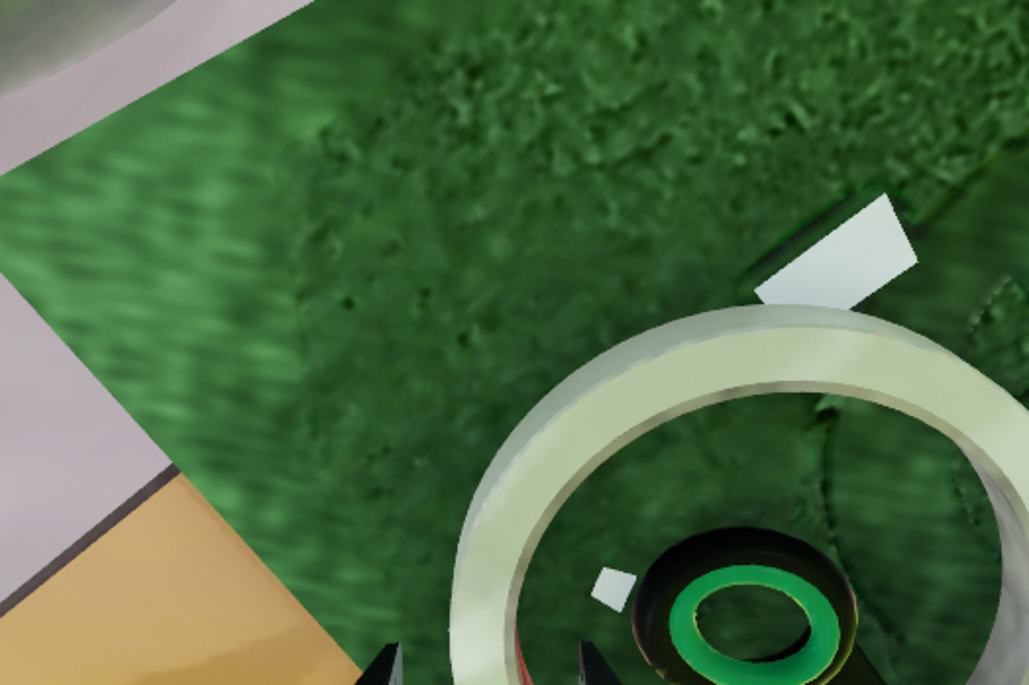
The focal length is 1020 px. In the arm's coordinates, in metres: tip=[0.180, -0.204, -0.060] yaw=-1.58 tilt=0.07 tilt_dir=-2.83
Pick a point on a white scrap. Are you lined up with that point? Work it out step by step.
White scrap: at (878, 250)
Where the gripper would land: (493, 641)
Gap right in the picture ≈ 0.056 m
Gap up in the picture ≈ 0.055 m
Picture right, in the arm's axes = (cos(yaw), sin(yaw)) = (cos(-1.58), sin(-1.58)) = (-0.009, -1.000)
Picture up, in the arm's axes = (-sin(yaw), cos(yaw)) = (1.000, -0.009)
Move = gap right · picture right + gap up · picture up = 0.056 · (-0.009, -1.000) + 0.055 · (1.000, -0.009) = (0.054, -0.056) m
Goal = tip + move = (0.180, -0.204) + (0.054, -0.056) = (0.234, -0.260) m
Distance to move = √(0.054² + (-0.056)²) = 0.078 m
Lined up (within 0.02 m)? 0.078 ≥ 0.02, so no
